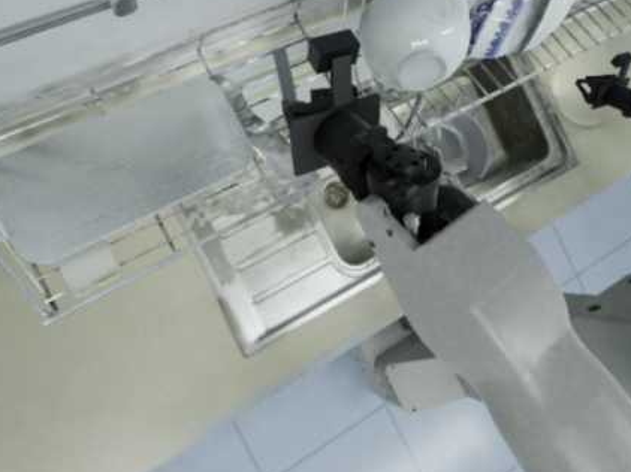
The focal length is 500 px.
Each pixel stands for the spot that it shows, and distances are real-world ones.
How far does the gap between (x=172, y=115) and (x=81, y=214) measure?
0.472 ft

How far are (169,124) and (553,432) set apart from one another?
18.15 inches

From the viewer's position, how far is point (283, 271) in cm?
129.6

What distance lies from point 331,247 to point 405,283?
926 mm

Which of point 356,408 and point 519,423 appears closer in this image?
point 519,423

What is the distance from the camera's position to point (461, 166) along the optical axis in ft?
5.502

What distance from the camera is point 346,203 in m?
1.562

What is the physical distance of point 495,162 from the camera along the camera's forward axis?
5.677ft

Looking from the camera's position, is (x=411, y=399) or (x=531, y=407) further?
(x=411, y=399)

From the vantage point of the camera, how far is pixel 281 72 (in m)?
0.623

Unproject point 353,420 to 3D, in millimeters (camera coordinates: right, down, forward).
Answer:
(163, 794, 2198)

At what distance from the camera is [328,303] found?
131.6 cm

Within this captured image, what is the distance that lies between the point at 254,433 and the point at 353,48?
1.910 metres

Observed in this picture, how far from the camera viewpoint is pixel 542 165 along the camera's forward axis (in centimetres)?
155.8

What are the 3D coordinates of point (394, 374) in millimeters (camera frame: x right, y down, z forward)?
(288, 507, 1874)

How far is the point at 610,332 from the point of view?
0.982 metres
